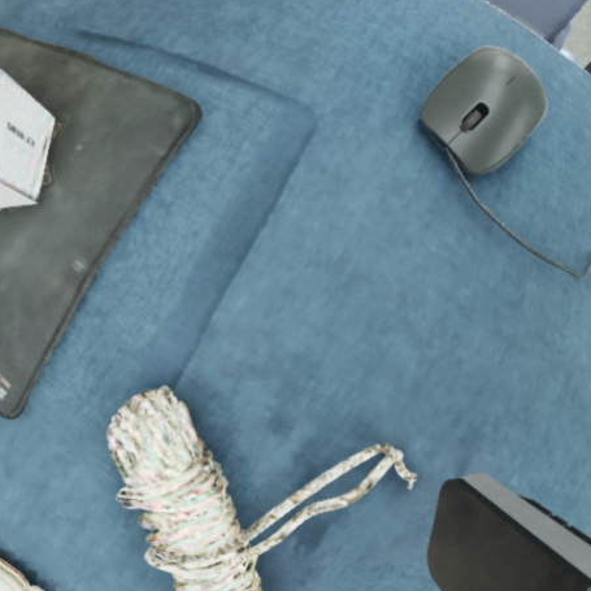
Prompt: Could you check which is nearer to the camera, the coiled rope near column 198, row 551 or the gray computer mouse near column 503, row 92?
Response: The coiled rope

Prompt: Could you check which is nearer to the camera, the point at column 114, row 152 or the point at column 134, row 448?
Response: The point at column 134, row 448

Prompt: Could you check which is nearer to the camera, the point at column 14, row 177 or the point at column 81, row 90?
Response: The point at column 14, row 177

Prompt: Could you check which is nearer to the camera, the point at column 30, row 221 or the point at column 148, row 525?
Response: The point at column 148, row 525

Prompt: I want to know how far the point at column 494, row 133 is from the camera. Report lengths in meters. Roughly is fine.
Response: 0.19 metres

